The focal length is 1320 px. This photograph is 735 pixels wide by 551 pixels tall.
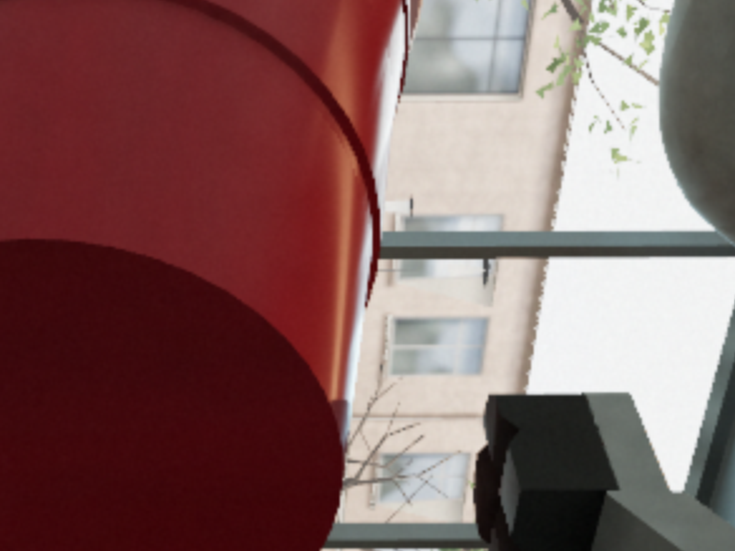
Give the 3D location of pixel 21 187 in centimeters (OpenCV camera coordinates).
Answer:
(-3.1, -0.8, 11.6)

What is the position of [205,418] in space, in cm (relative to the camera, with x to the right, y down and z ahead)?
(-1.5, 1.4, 12.4)

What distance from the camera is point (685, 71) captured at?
1.319ft

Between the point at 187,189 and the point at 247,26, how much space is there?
0.030 metres

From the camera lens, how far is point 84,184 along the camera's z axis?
11.7 centimetres

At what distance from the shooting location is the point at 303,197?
0.444 feet

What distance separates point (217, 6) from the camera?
0.143 m

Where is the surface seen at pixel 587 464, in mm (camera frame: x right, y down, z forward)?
(21, 19, 132)

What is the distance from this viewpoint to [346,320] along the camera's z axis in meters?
0.136

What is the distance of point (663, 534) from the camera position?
123 millimetres

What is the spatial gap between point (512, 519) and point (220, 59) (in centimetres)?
5.6

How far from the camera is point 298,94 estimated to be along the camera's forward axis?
0.477 ft

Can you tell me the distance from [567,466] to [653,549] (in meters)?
0.012

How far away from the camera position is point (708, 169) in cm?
40.5

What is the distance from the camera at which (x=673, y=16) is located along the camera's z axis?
42.2cm

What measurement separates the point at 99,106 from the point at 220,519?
0.140 feet
